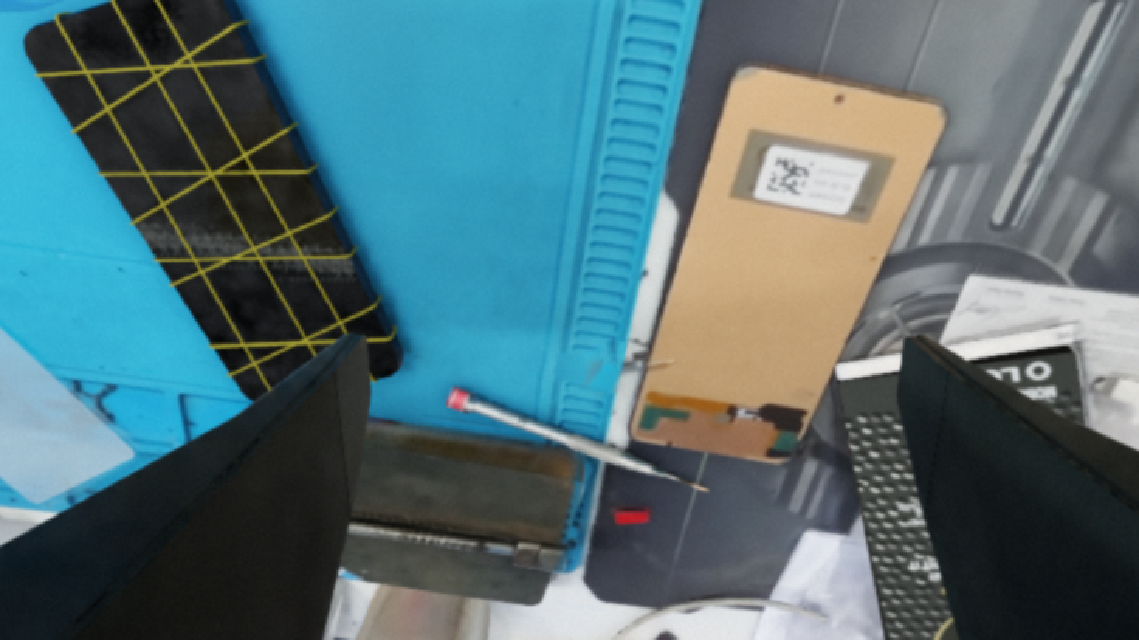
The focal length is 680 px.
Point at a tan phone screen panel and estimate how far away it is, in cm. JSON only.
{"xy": [778, 160], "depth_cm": 24.6}
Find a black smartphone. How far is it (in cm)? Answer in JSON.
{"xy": [237, 234], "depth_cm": 26.0}
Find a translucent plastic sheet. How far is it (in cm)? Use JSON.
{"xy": [65, 442], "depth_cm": 32.2}
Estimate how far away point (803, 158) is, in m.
0.25
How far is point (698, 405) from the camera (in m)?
0.30
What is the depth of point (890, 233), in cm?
25.9
